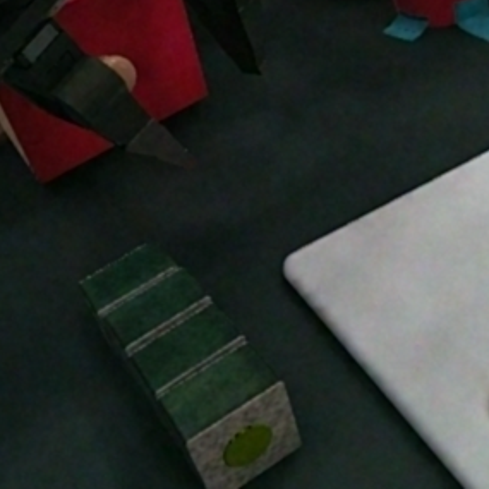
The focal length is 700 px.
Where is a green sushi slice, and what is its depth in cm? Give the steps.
Position in the image: (175, 304)
Opposite edges: (123, 356), (210, 298)
Size in pixels = √((210 − 123)² + (356 − 298)²) = 105 px
Real size ≈ 3.8 cm
Distance = focal length × real size ÷ size in pixels = 700 × 3.8 ÷ 105 = 25.3 cm
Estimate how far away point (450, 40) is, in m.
0.41
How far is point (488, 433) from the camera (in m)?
0.22
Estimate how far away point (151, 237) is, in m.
0.35
